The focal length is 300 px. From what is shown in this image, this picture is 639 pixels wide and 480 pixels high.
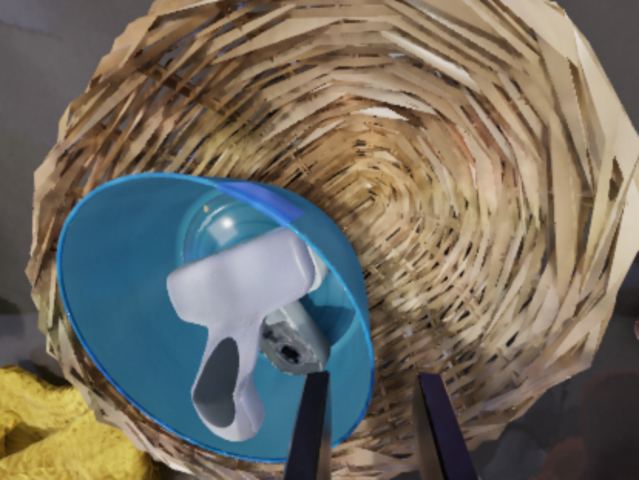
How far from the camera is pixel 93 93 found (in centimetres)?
9.5

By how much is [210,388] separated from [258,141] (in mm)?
95

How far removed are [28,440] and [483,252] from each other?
1.294ft

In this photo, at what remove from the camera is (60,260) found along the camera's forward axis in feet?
0.392

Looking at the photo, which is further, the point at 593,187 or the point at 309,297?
the point at 309,297

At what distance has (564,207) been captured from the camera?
65mm

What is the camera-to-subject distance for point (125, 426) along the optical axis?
0.160 metres

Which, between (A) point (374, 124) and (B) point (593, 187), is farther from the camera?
(A) point (374, 124)

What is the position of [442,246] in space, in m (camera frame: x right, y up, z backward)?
(0.055, -0.003, -0.122)

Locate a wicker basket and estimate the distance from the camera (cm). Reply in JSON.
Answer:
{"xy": [405, 11], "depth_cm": 6.9}

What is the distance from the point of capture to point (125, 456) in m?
0.238

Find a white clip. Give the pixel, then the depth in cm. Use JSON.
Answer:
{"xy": [258, 301], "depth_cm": 11.6}

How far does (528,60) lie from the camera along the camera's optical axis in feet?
0.190

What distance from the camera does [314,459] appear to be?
0.061 meters

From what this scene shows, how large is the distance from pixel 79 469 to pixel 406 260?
0.901 feet

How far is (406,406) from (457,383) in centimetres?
2.6

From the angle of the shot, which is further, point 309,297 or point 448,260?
point 309,297

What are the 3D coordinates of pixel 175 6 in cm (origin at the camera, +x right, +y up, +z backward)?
(-3.3, 5.7, -7.9)

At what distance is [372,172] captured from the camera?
12.6 cm
